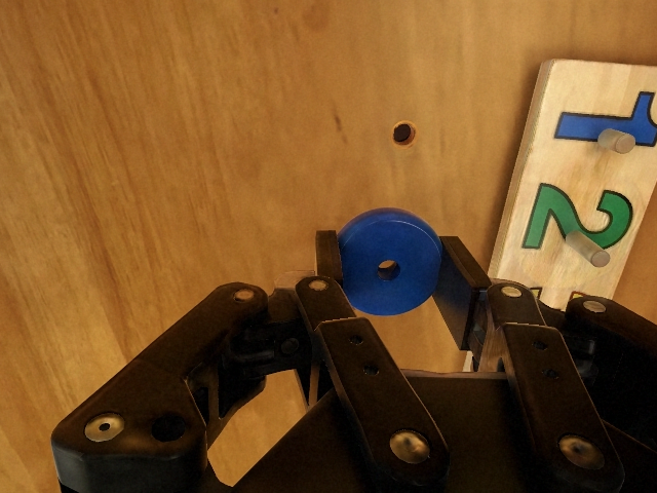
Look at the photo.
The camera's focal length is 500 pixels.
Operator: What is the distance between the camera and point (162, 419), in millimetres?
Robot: 81 millimetres.
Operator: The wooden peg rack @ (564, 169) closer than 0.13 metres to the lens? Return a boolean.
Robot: False
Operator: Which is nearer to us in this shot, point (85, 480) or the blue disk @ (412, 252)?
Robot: Point (85, 480).
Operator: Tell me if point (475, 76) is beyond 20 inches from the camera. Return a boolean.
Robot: False
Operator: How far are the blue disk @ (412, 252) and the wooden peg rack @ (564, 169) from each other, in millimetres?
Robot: 79 millimetres.
